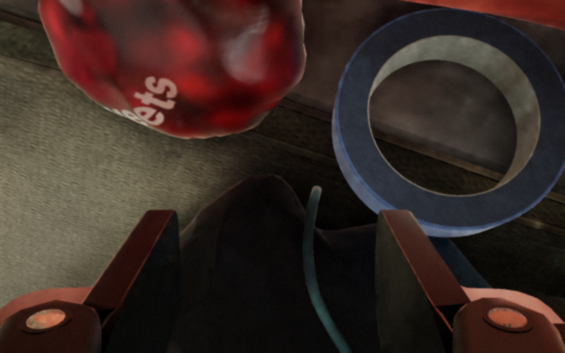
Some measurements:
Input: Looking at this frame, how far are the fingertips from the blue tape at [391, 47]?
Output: 16.5 cm.
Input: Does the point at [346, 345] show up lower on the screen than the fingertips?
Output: Yes.
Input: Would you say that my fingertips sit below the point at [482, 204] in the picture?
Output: Yes.
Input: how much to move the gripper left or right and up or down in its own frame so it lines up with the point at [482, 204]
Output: Move 8.7 cm to the right and 3.1 cm down.
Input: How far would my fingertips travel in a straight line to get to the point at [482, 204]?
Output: I estimate 14.7 cm.
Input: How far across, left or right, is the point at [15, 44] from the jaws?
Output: Close to 14.8 cm to the left.
